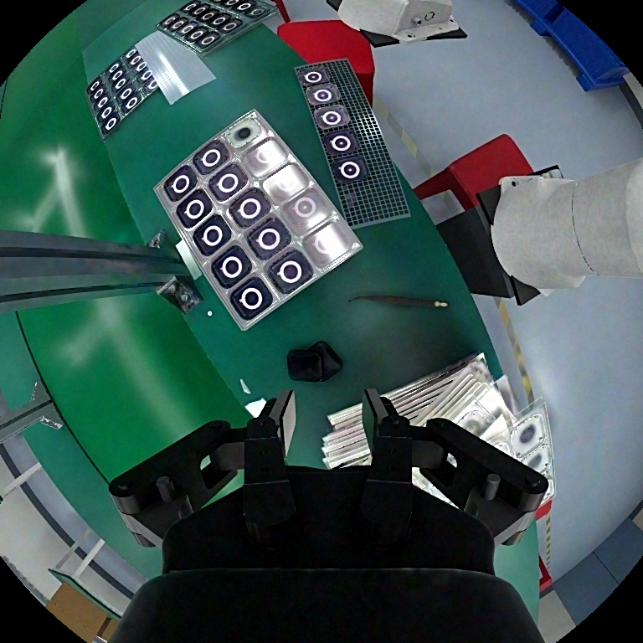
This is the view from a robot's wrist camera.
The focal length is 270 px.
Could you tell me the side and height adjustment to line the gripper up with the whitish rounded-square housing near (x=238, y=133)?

Left: 4.2 inches, up: 10.1 inches

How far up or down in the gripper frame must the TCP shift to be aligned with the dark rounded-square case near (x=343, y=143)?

Up: 10.0 inches

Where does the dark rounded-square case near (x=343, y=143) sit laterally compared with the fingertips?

Right: 0.8 inches

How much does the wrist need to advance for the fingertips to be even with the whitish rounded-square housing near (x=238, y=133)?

5.9 inches

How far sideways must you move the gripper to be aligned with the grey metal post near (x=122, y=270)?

Left: 7.3 inches

